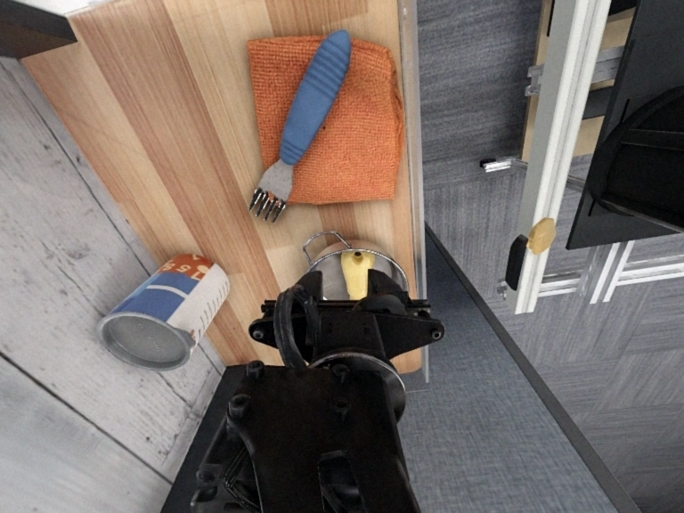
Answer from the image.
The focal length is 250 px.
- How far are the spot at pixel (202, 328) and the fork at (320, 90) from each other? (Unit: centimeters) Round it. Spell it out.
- Twenty centimetres.
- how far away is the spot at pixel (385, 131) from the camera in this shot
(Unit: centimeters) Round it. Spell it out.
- Eighteen centimetres.
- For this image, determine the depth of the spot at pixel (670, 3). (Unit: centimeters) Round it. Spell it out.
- Fifteen centimetres.
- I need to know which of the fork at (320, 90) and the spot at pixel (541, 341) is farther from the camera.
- The spot at pixel (541, 341).
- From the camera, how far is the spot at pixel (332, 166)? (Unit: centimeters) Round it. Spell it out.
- Nineteen centimetres.
